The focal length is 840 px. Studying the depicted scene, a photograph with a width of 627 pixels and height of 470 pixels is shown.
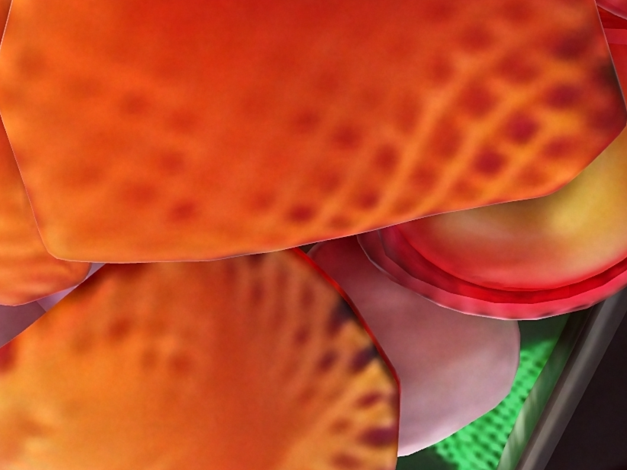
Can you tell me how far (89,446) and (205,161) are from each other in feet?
0.235

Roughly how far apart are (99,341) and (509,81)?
0.317 ft

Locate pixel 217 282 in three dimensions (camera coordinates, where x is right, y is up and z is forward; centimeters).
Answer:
(-2.1, -1.0, 18.3)

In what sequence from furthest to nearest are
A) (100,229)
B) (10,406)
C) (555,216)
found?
1. (555,216)
2. (10,406)
3. (100,229)

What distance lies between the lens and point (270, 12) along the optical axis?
0.443 feet

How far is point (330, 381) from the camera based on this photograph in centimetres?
18.5

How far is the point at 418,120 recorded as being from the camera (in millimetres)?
141

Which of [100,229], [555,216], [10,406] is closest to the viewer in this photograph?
[100,229]

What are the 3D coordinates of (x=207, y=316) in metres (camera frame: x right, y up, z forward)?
(-0.023, -0.018, 0.183)

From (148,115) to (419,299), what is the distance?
0.133 meters

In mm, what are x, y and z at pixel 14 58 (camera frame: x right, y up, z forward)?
(-41, 24, 114)

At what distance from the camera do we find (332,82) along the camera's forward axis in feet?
0.454

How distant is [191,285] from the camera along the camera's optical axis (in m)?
0.182

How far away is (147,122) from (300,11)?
32 millimetres

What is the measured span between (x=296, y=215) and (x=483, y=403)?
140mm

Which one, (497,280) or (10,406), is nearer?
(10,406)

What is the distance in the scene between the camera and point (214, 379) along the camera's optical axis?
18.4cm

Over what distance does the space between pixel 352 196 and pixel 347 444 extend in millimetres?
67

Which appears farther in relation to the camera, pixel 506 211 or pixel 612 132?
pixel 506 211

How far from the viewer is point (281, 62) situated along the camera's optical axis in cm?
13.7

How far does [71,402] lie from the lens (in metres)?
0.168

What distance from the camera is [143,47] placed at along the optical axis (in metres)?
0.125
